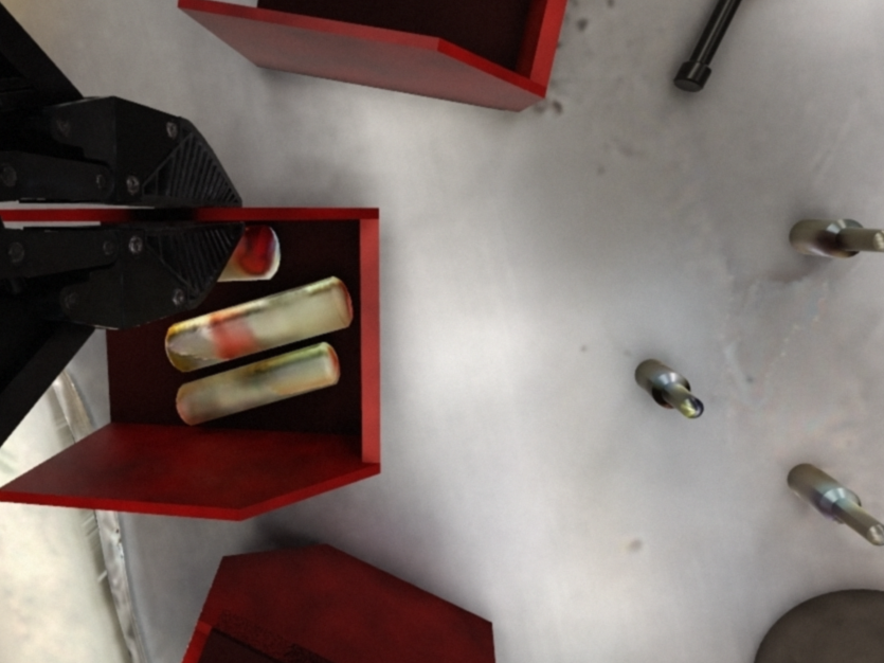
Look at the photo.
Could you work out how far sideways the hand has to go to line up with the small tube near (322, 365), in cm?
Right 3.9 cm.
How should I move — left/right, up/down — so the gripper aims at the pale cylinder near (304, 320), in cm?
Right 3.2 cm and down 4.1 cm.
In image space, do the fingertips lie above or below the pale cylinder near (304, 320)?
Above.
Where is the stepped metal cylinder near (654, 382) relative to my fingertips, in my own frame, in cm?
Right 17.1 cm, down 6.9 cm and forward 4.2 cm.
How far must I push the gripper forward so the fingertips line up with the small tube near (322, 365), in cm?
1.4 cm.
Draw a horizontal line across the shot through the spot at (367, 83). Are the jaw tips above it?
No.
